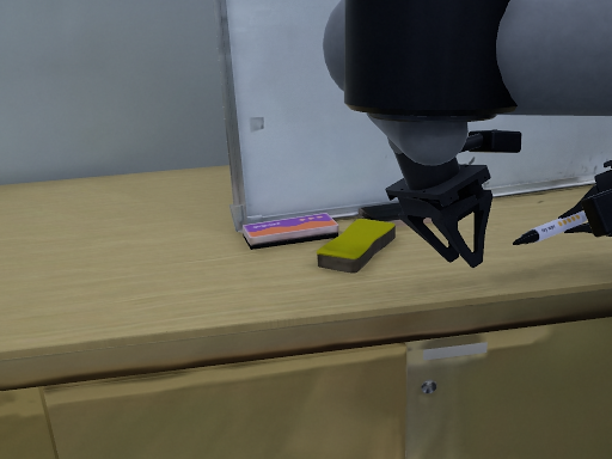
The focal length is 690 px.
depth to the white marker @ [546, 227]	81.8 centimetres
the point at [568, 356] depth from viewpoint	86.0 centimetres
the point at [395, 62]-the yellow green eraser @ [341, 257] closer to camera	the point at [395, 62]
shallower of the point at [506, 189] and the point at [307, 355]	the point at [307, 355]
